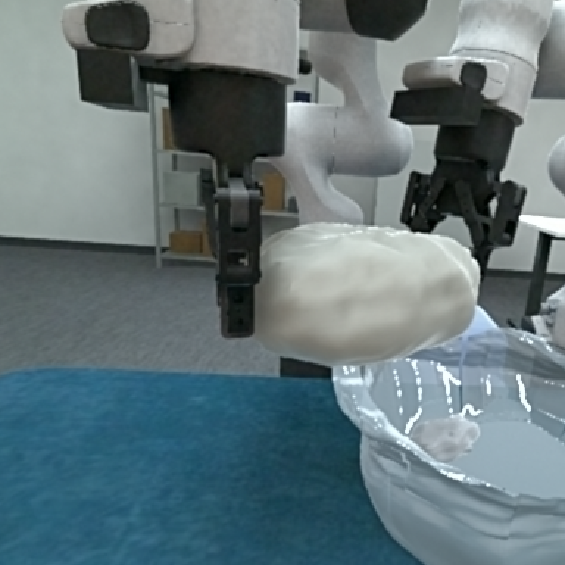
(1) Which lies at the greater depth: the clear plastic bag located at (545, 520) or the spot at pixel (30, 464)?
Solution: the spot at pixel (30, 464)
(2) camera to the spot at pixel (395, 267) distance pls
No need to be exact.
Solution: approximately 0.32 m
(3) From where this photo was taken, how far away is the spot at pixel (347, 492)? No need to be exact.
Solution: approximately 0.47 m
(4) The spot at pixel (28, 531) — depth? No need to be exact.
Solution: approximately 0.45 m
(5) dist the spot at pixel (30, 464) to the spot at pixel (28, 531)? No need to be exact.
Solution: approximately 0.10 m
